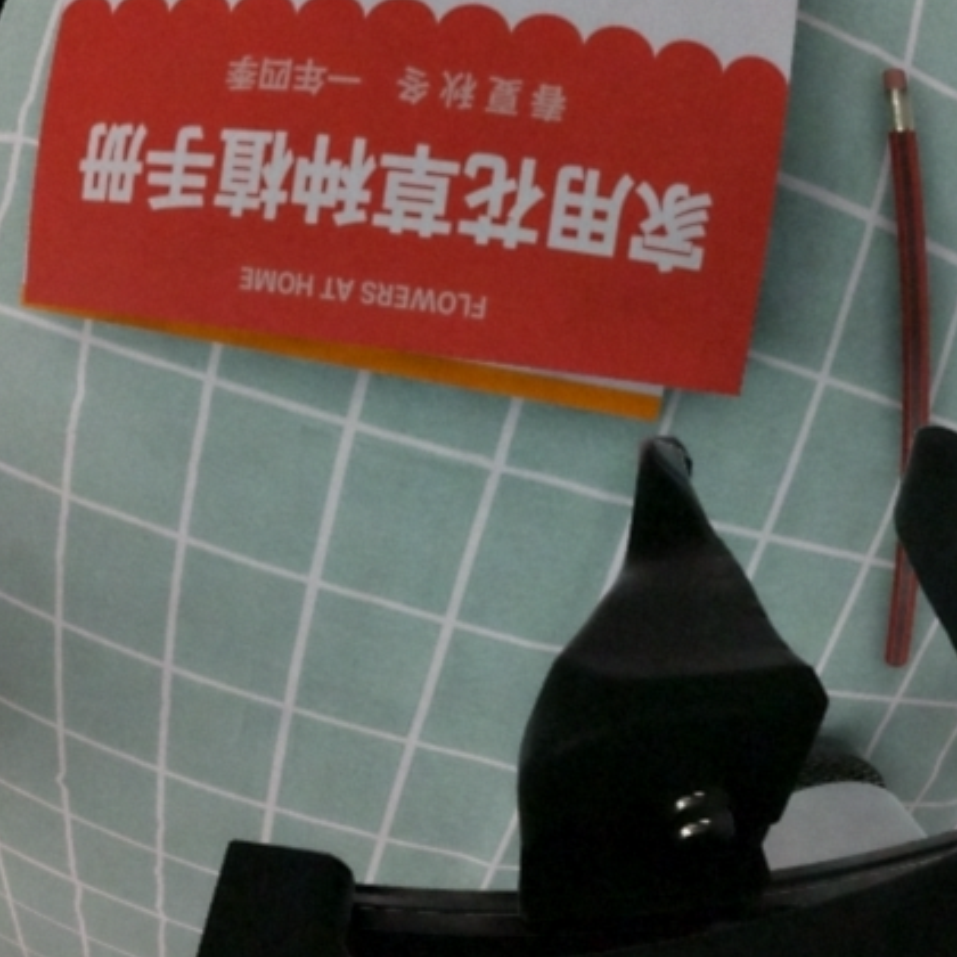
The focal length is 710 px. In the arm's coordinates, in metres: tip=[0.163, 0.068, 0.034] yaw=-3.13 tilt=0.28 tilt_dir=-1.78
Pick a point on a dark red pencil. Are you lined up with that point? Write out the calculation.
Dark red pencil: pixel (910, 383)
Spot straight below the gripper: (689, 396)
Error right in the picture ≈ 0.065 m
Error up in the picture ≈ 0.002 m
Picture right, in the arm's axes = (cos(yaw), sin(yaw)) = (cos(-3.13), sin(-3.13)) = (-1.000, -0.012)
Picture up, in the arm's axes = (-sin(yaw), cos(yaw)) = (0.012, -1.000)
Move = error right * picture right + error up * picture up = 0.065 * (-1.000, -0.012) + 0.002 * (0.012, -1.000) = (-0.065, -0.003) m
Target = tip + move = (0.163, 0.068) + (-0.065, -0.003) = (0.098, 0.065) m
Distance to move = sqrt((-0.065)^2 + (-0.003)^2) = 0.065 m
Lined up (within 0.02 m)? 0.065 >= 0.02, so no
